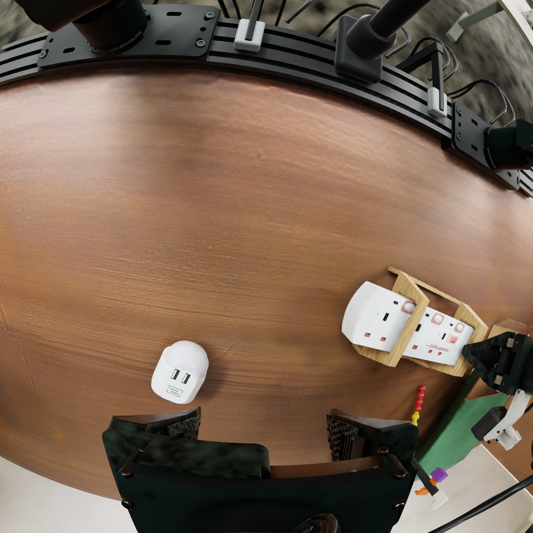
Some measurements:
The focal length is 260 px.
Estimate the vertical offset, in the gripper frame, from the end-effector axis to the white charger adapter.
Answer: up by 2.0 centimetres
Gripper needs to go left or right to reach the white charger adapter?
Answer: left
Need to align with point [394, 290]: what's my horizontal and vertical correction?
Answer: right by 14.5 centimetres, up by 8.5 centimetres
Please state the horizontal and vertical adjustment that aligns the gripper's axis with point [375, 145].
Answer: right by 12.4 centimetres, up by 24.6 centimetres
fingers to point [36, 180] how far
Answer: 32.5 centimetres
Along the tool's pointing axis, how far past the tip is the white charger adapter?
Answer: 7.0 centimetres
